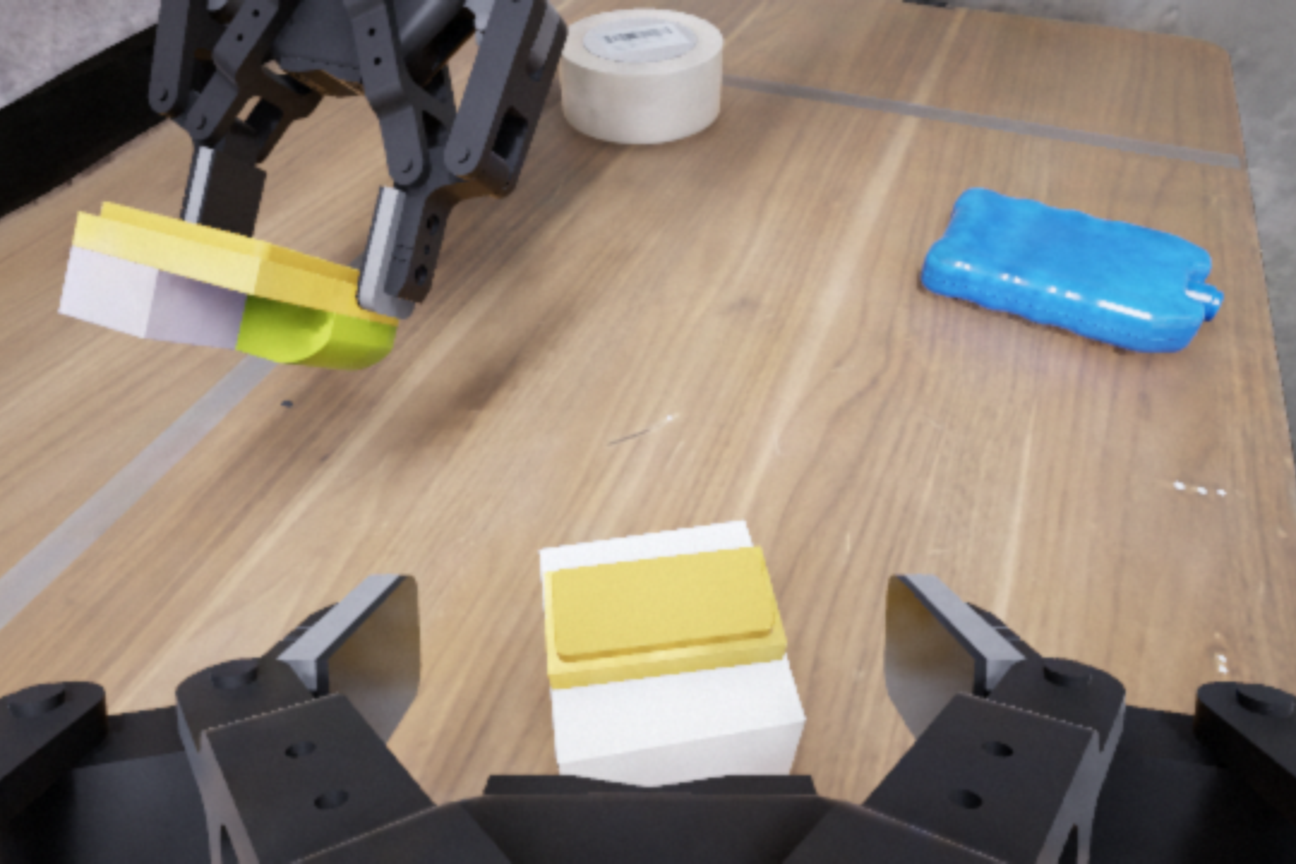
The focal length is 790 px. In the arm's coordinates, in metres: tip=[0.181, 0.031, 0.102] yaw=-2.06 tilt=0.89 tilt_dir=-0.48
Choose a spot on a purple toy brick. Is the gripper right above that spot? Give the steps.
Purple toy brick: at (123, 294)
Going straight down, the gripper lands at: (658, 852)
Offset right in the image ≈ -0.144 m
Offset up in the image ≈ 0.103 m
Image right, in the arm's axes = (cos(yaw), sin(yaw)) = (cos(-2.06), sin(-2.06)) = (-0.470, -0.883)
Image up, in the arm's axes = (-sin(yaw), cos(yaw)) = (0.883, -0.470)
Move = offset right × image right + offset up × image up = -0.144 × (-0.470, -0.883) + 0.103 × (0.883, -0.470) = (0.159, 0.079) m
Target = tip + move = (0.181, 0.031) + (0.159, 0.079) = (0.340, 0.110) m
Distance to move = √(0.159² + 0.079²) = 0.178 m
Lined up (within 0.02 m)? 0.178 ≥ 0.02, so no
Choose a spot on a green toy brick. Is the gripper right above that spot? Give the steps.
Green toy brick: at (373, 339)
Going straight down, the gripper lands at: (658, 852)
Offset right in the image ≈ -0.090 m
Offset up in the image ≈ 0.124 m
Image right, in the arm's axes = (cos(yaw), sin(yaw)) = (cos(-2.06), sin(-2.06)) = (-0.470, -0.883)
Image up, in the arm's axes = (-sin(yaw), cos(yaw)) = (0.883, -0.470)
Move = offset right × image right + offset up × image up = -0.090 × (-0.470, -0.883) + 0.124 × (0.883, -0.470) = (0.152, 0.021) m
Target = tip + move = (0.181, 0.031) + (0.152, 0.021) = (0.333, 0.052) m
Distance to move = √(0.152² + 0.021²) = 0.153 m
Lined up (within 0.02 m)? 0.153 ≥ 0.02, so no
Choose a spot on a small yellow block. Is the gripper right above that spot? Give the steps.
Small yellow block: at (716, 615)
Going straight down, the gripper lands at: (658, 852)
Offset right in the image ≈ 0.016 m
Offset up in the image ≈ 0.037 m
Image right, in the arm's axes = (cos(yaw), sin(yaw)) = (cos(-2.06), sin(-2.06)) = (-0.470, -0.883)
Image up, in the arm's axes = (-sin(yaw), cos(yaw)) = (0.883, -0.470)
Move = offset right × image right + offset up × image up = 0.016 × (-0.470, -0.883) + 0.037 × (0.883, -0.470) = (0.025, -0.032) m
Target = tip + move = (0.181, 0.031) + (0.025, -0.032) = (0.206, -0.001) m
Distance to move = √(0.025² + (-0.032)²) = 0.041 m
Lined up (within 0.02 m)? 0.041 ≥ 0.02, so no
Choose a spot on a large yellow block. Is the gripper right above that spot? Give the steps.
Large yellow block: at (258, 277)
Going straight down, the gripper lands at: (658, 852)
Offset right in the image ≈ -0.102 m
Offset up in the image ≈ 0.098 m
Image right, in the arm's axes = (cos(yaw), sin(yaw)) = (cos(-2.06), sin(-2.06)) = (-0.470, -0.883)
Image up, in the arm's axes = (-sin(yaw), cos(yaw)) = (0.883, -0.470)
Move = offset right × image right + offset up × image up = -0.102 × (-0.470, -0.883) + 0.098 × (0.883, -0.470) = (0.134, 0.044) m
Target = tip + move = (0.181, 0.031) + (0.134, 0.044) = (0.315, 0.075) m
Distance to move = √(0.134² + 0.044²) = 0.141 m
Lined up (within 0.02 m)? 0.141 ≥ 0.02, so no
